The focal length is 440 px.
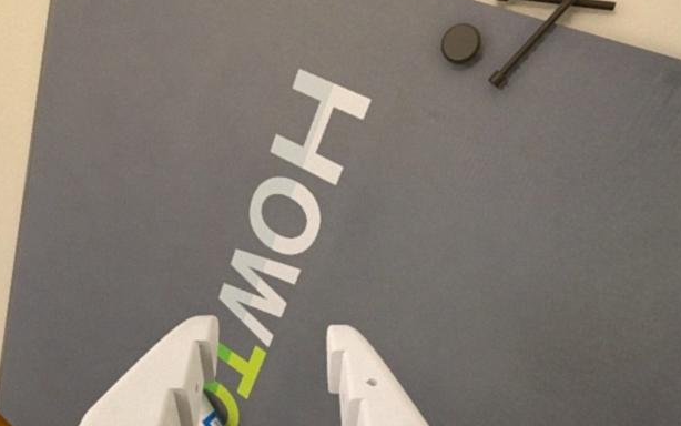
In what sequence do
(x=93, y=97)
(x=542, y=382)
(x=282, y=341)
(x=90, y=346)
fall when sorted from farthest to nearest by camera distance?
(x=90, y=346) > (x=93, y=97) > (x=282, y=341) > (x=542, y=382)

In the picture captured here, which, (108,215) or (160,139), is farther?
(108,215)

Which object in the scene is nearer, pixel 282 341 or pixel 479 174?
pixel 479 174

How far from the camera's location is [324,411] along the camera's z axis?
9.39 inches

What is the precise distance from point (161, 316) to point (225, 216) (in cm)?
8.7

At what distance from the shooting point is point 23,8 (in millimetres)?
280

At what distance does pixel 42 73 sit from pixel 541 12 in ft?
0.963

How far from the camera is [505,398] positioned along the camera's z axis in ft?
0.661

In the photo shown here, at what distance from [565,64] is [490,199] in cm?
5.8

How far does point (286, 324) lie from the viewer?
0.239 meters

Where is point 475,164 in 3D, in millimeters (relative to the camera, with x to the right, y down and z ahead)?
(57, -21, 190)

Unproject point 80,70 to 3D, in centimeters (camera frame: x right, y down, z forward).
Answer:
(-16.3, -8.9, 26.5)

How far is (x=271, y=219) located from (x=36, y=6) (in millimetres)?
218

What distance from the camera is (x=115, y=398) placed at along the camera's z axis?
0.061m

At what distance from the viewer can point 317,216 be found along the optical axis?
221mm

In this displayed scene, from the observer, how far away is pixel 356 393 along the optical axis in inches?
2.61

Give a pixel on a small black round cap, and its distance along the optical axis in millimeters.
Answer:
(456, 43), 180 millimeters

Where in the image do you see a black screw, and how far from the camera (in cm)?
(512, 62), 17.5 cm

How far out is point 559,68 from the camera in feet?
0.568
